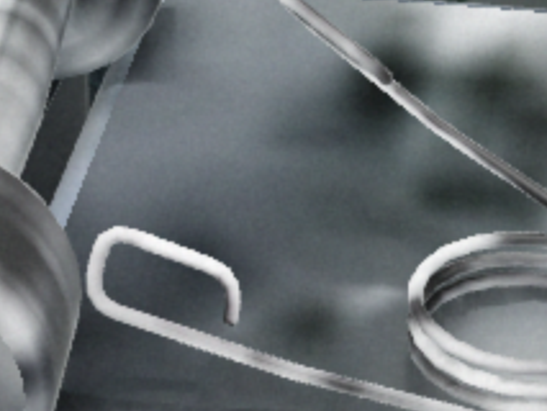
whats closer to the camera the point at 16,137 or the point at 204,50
The point at 16,137.
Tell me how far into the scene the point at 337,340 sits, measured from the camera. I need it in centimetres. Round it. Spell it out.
Fifty-six centimetres.
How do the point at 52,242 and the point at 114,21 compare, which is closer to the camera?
The point at 52,242.
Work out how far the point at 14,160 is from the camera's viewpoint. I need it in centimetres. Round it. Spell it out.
Fifty-six centimetres.
